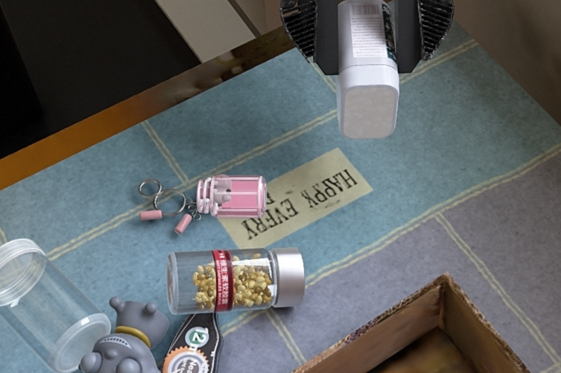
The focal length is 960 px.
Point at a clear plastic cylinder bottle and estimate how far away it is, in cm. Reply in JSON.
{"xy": [23, 285], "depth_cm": 65.5}
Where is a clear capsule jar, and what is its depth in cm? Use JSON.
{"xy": [220, 271], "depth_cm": 65.5}
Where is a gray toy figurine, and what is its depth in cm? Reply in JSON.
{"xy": [132, 368], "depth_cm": 62.7}
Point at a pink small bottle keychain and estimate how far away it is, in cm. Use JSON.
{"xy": [236, 191], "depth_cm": 71.9}
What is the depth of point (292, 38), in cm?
65.9
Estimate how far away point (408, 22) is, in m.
0.652
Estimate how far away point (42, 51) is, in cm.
124.8
